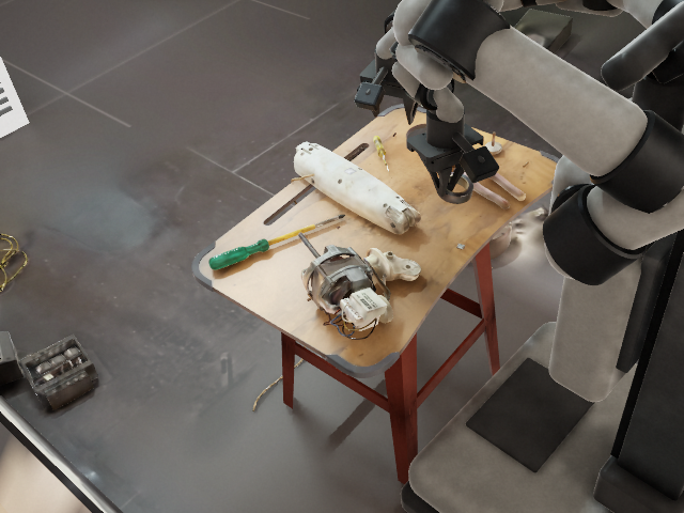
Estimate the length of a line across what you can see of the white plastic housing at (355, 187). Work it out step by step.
True size ~ 7.1 cm
Opposite edges: (344, 206), (366, 171)
Apparent size = sqrt((366 - 344)**2 + (206 - 171)**2) = 41 px
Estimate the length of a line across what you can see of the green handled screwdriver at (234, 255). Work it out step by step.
True size ~ 10.2 cm
Opposite edges: (209, 265), (268, 243)
Apparent size = sqrt((268 - 209)**2 + (265 - 243)**2) = 63 px
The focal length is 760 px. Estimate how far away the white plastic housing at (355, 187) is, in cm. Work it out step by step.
Distance from the camera = focal length * true size / apparent size = 760 * 7.1 / 41 = 131.6 cm
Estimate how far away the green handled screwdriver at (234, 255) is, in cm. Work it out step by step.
Distance from the camera = focal length * true size / apparent size = 760 * 10.2 / 63 = 123.0 cm
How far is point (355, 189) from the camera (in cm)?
128.9
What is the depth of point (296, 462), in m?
1.560
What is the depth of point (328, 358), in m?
1.096
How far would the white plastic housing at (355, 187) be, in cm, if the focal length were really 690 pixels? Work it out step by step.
Distance from the camera = focal length * true size / apparent size = 690 * 7.1 / 41 = 119.5 cm
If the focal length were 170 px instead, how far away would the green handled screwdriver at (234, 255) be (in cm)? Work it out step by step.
Distance from the camera = focal length * true size / apparent size = 170 * 10.2 / 63 = 27.5 cm
